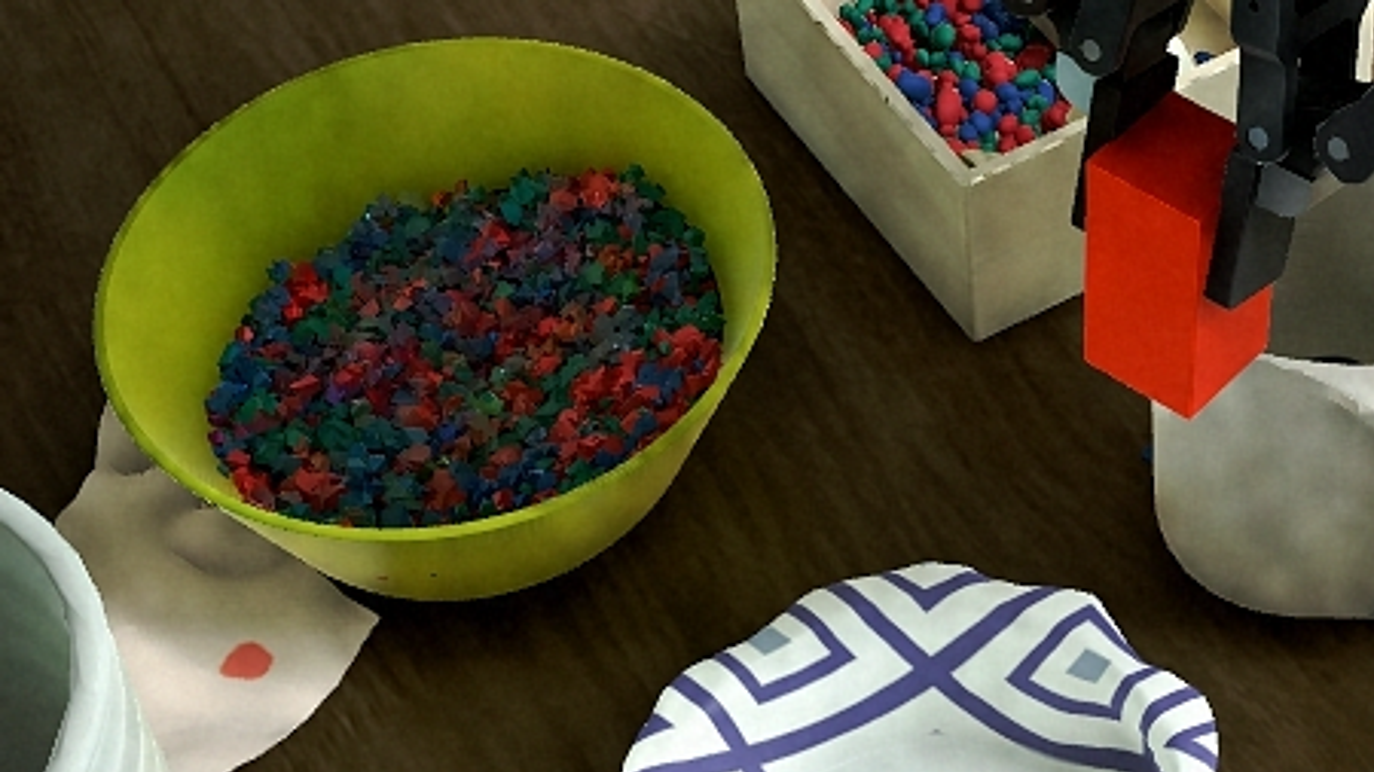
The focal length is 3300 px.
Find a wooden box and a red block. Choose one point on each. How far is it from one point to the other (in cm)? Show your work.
Wooden box: at (951, 202), depth ~ 87.7 cm
Red block: at (1140, 282), depth ~ 69.2 cm
Offset across the image ~ 5.5 cm
Depth offset = 87.7 - 69.2 = 18.5 cm
Straight-line distance = sqrt(offset across the image**2 + depth offset**2) = sqrt(5.5**2 + 18.5**2) = 19.3 cm
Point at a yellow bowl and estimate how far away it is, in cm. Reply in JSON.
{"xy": [273, 202], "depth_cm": 89.7}
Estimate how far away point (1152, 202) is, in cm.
67.3
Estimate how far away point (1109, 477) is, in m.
0.879
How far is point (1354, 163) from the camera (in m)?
0.641
